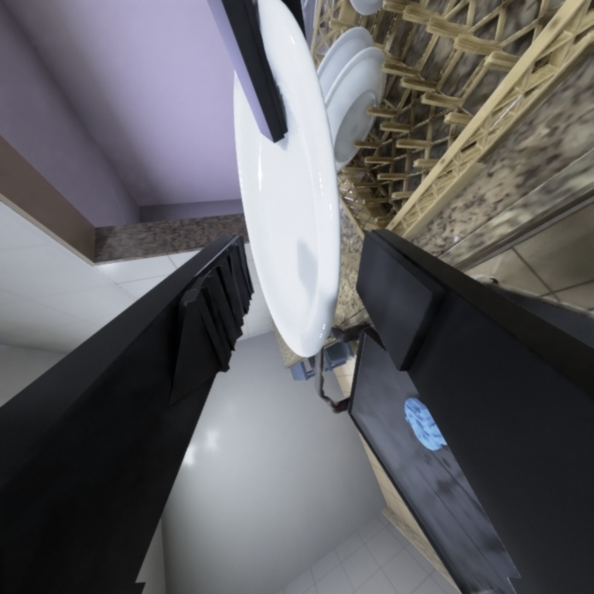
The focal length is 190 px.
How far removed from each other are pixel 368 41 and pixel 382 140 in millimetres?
153

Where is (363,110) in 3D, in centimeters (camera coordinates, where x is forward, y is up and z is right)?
(36.5, 36.6, 13.2)

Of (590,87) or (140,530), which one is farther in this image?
(590,87)

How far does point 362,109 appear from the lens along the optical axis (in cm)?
36.0

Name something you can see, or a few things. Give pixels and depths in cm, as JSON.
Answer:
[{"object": "beige dish rack", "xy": [503, 104], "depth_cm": 20.5}, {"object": "white plate", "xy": [300, 230], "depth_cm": 11.9}]

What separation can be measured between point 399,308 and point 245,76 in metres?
0.12

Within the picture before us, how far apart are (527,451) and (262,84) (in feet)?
0.45

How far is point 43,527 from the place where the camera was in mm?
18

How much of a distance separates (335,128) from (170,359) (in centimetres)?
46.6

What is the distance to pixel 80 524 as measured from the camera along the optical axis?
0.068ft

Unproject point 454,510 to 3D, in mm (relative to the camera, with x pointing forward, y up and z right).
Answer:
(465, -535, 395)

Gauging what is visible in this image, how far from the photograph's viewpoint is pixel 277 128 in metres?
0.10

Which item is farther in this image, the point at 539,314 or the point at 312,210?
the point at 539,314

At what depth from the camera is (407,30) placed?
350 mm

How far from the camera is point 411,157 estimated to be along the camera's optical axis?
39.9cm

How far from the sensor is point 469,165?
27.7 cm

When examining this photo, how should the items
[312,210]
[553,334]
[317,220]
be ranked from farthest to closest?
[312,210], [317,220], [553,334]

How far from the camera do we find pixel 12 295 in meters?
0.86
